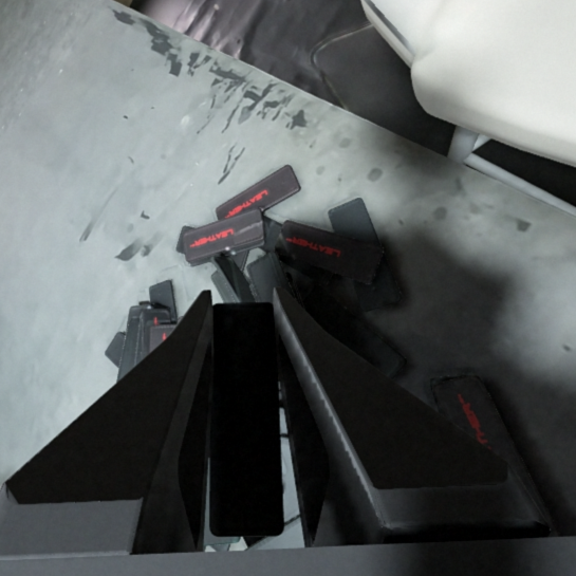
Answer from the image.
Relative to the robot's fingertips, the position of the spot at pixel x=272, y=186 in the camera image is higher.
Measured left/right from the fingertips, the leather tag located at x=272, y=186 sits 2.5 cm right.
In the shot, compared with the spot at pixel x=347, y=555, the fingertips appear higher.
